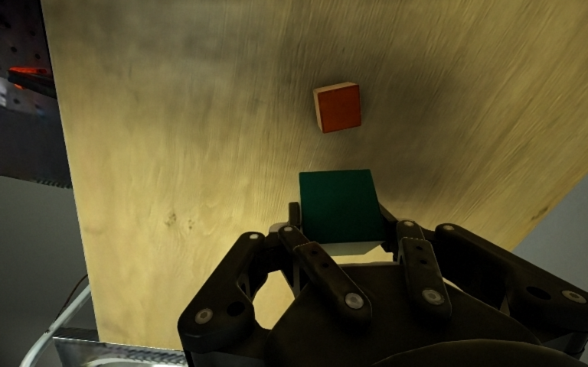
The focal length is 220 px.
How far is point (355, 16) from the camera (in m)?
0.21
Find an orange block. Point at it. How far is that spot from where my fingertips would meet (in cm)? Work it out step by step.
Where the fingertips would meet: pixel (332, 210), depth ≈ 17.3 cm
Orange block: pixel (341, 105), depth ≈ 20.9 cm
Ahead = object depth - fingertip depth = 20.9 - 17.3 = 3.6 cm
Right of the fingertips ≈ 1.5 cm
Down from the fingertips ≈ -9.5 cm
Straight-line distance = √(ahead² + right² + down²) = √(3.6² + 1.5² + (-9.5)²) = 10.3 cm
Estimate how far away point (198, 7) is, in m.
0.20
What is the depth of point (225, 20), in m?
0.21
